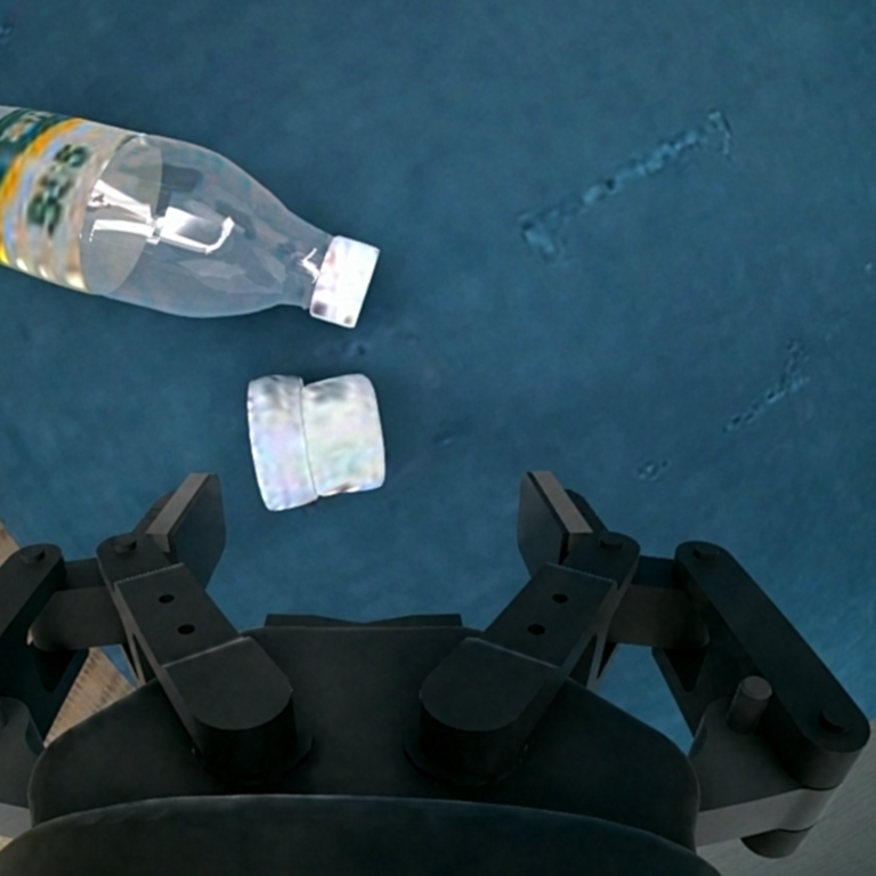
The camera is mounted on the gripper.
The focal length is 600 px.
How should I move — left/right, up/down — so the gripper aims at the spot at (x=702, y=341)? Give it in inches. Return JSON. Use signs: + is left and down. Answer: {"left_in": -6.1, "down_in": -1.1}
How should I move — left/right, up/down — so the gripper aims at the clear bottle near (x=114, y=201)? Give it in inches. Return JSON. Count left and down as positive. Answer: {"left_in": 3.4, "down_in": -3.4}
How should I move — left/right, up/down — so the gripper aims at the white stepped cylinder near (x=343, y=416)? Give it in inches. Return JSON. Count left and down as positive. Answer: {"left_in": 0.4, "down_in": -0.1}
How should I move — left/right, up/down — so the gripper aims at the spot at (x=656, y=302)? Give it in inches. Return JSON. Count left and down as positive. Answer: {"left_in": -5.1, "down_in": -1.8}
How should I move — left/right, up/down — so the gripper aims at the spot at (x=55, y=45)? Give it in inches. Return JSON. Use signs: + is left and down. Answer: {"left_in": 5.9, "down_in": -6.9}
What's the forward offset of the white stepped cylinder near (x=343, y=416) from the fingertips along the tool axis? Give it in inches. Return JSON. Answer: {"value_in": 2.8}
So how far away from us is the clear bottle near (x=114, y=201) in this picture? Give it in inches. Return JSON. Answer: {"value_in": 6.9}
